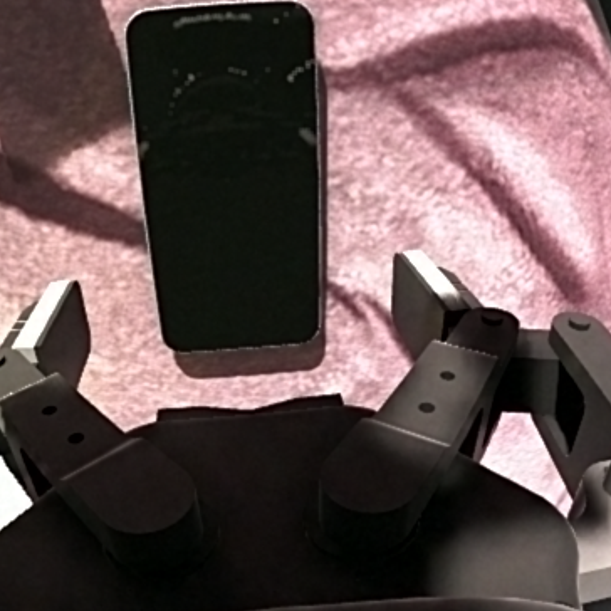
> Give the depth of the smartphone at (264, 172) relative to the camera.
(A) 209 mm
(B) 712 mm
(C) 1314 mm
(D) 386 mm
(A)
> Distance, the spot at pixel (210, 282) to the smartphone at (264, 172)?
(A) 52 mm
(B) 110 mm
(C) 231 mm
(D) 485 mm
(A)
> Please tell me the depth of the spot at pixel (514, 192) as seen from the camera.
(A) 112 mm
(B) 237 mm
(B)
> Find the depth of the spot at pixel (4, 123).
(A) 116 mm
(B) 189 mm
(B)
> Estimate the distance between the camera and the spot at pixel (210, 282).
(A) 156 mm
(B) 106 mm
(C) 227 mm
(C)
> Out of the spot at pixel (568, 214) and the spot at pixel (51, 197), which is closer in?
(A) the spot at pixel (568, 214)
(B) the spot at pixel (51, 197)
(B)
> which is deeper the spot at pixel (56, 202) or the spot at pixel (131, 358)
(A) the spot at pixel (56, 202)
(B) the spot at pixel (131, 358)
(B)
